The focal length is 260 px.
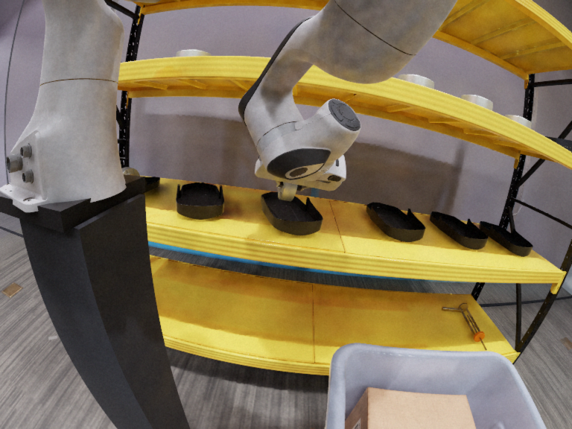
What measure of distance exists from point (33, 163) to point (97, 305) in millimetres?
187

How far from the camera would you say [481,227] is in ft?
2.981

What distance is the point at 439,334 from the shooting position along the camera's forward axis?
89.2 centimetres

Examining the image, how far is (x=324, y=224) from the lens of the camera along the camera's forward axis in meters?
0.778

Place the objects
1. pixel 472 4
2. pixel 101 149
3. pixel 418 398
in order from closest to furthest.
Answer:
pixel 101 149
pixel 418 398
pixel 472 4

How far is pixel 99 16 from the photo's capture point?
180 millimetres

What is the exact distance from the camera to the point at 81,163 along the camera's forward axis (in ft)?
0.745

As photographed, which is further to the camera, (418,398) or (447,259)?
(447,259)

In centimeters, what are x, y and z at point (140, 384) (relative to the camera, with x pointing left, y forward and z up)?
(25.2, 33.9, -29.4)

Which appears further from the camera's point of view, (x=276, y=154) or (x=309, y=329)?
(x=309, y=329)

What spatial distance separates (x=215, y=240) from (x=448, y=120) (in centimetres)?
84.6

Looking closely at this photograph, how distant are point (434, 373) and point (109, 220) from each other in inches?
26.00

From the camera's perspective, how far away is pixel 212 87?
93.9 cm

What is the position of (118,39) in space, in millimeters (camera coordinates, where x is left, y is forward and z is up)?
(202, 223, 211)

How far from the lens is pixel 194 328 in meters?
0.825

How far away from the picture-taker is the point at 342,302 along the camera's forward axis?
108.0cm

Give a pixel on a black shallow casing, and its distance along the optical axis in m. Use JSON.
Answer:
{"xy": [412, 227], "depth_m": 0.798}

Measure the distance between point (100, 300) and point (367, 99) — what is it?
3.007 ft
